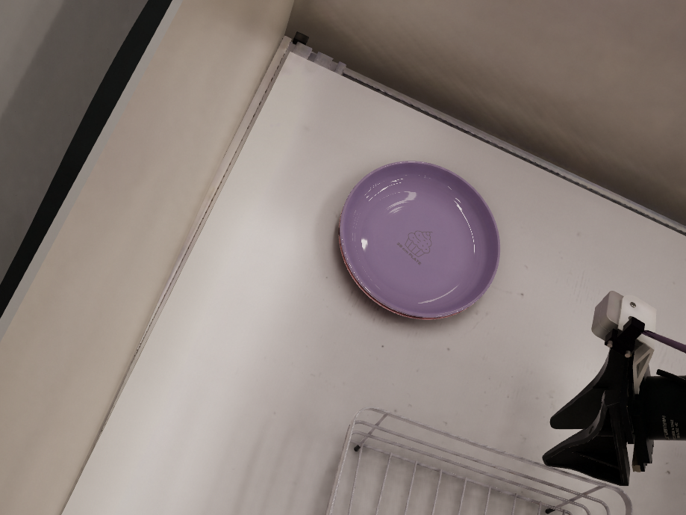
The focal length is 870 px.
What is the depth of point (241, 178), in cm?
104.7
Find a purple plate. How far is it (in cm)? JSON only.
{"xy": [425, 245], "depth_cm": 105.0}
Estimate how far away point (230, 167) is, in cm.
107.2
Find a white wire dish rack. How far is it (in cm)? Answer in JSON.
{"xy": [328, 509], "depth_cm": 82.9}
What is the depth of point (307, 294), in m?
1.017
